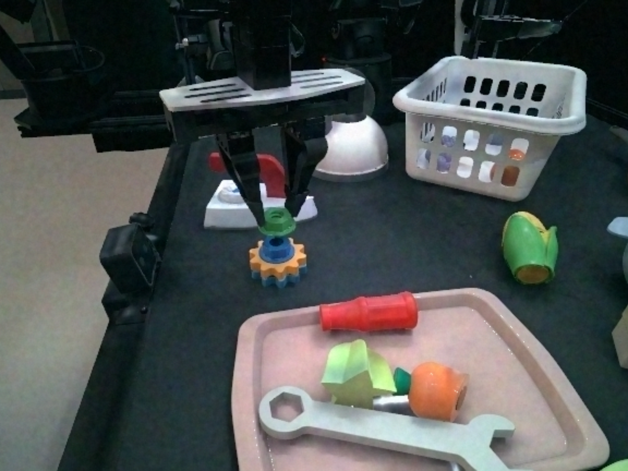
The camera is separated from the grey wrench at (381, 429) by 23.9 centimeters.
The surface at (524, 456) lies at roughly 24.0 centimeters from the camera.
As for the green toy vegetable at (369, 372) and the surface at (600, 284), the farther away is the surface at (600, 284).
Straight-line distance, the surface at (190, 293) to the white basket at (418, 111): 31.4 centimeters.
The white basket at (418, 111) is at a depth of 44.8 centimeters.
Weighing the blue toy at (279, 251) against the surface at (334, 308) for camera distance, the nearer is the surface at (334, 308).
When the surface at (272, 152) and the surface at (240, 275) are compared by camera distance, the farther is the surface at (272, 152).
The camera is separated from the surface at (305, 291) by 35.8 centimeters.
